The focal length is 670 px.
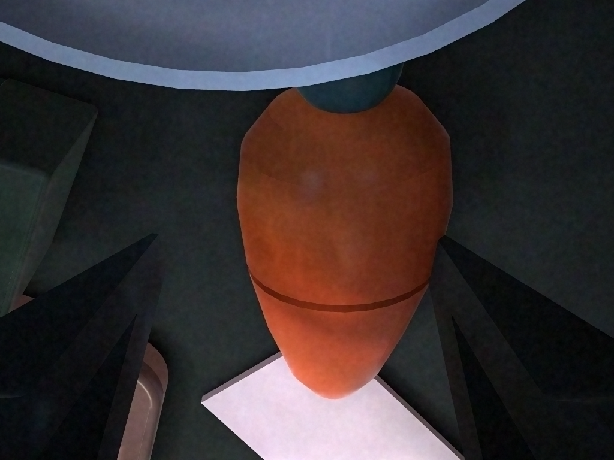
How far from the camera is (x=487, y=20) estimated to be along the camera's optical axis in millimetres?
80

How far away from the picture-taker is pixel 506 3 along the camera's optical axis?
0.079m

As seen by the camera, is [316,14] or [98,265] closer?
[316,14]

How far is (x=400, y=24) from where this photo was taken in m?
0.085

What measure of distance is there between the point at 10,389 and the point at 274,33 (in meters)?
0.057

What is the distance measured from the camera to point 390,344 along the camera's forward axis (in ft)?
0.469

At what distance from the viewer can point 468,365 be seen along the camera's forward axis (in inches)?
4.55

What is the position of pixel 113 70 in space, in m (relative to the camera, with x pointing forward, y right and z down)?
(0.084, -0.024, -0.020)

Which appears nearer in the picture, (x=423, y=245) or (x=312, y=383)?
(x=423, y=245)

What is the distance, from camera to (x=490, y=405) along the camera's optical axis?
0.367ft

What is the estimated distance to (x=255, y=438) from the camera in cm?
19.7

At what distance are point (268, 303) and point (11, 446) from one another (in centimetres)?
6.5

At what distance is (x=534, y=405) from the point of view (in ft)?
0.284

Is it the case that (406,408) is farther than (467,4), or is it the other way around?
(406,408)

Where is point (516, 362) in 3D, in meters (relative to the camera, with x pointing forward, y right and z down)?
(0.092, 0.029, 0.018)

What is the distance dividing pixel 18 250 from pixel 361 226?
66mm

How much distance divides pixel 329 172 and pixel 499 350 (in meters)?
0.040

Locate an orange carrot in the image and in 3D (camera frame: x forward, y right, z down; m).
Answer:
[343,204], at (0.115, 0.006, -0.004)
